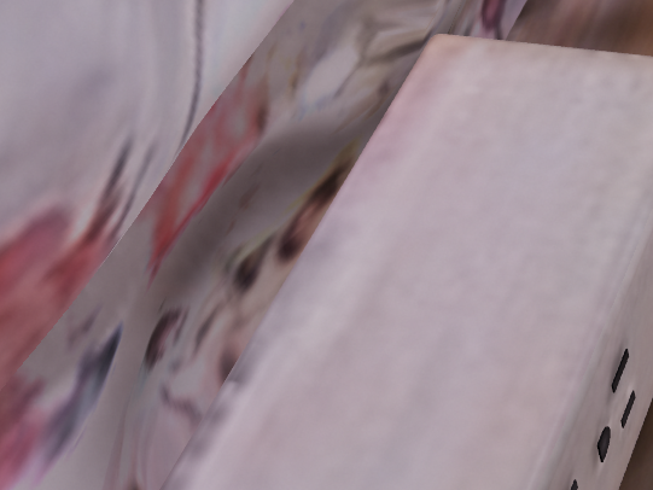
Which is at a greater distance from the camera, the point at column 136, row 74 or the point at column 618, row 147?
=> point at column 618, row 147
Depth of the white power socket box at column 395, row 442 from the viewer (mm)?
=> 245
Is the point at column 173, row 456 set back farther from the camera than the point at column 652, row 414?
=> Yes.
distance camera the point at column 226, row 213
In mm, please.
=> 360
Between the point at column 181, row 296 and the point at column 27, row 53, what's closest to the camera?
=> point at column 27, row 53
How far is the point at column 173, row 456 located from the white power socket box at column 395, row 442 (mm)?
=> 142
Give me the direct distance from the point at column 226, row 213 to the point at column 181, row 296. In mm, please.
=> 25
Estimate how far the point at column 136, row 74 lies from the point at column 618, row 147 in the physical scene. In mm, please.
=> 100
